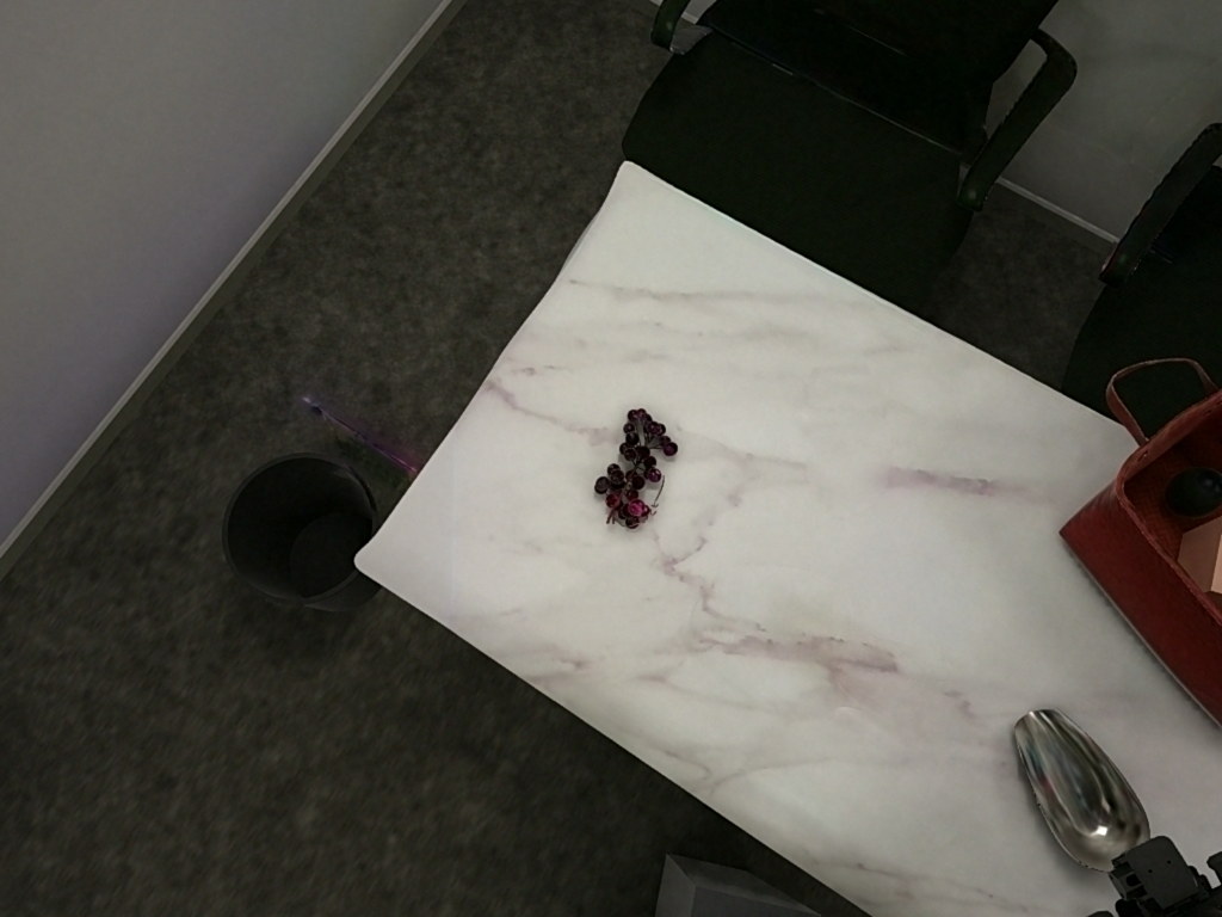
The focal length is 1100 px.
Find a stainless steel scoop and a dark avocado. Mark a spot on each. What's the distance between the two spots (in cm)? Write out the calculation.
Stainless steel scoop: pixel (1063, 756), depth ≈ 123.8 cm
Dark avocado: pixel (1204, 496), depth ≈ 124.3 cm
Offset across the image ≈ 33.5 cm
Depth offset = 124.3 − 123.8 = 0.5 cm
Straight-line distance = √(offset across the image² + depth offset²) = √(33.5² + 0.5²) = 33.5 cm
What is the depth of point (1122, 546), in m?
1.200
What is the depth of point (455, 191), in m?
2.276
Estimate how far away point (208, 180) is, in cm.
196.6
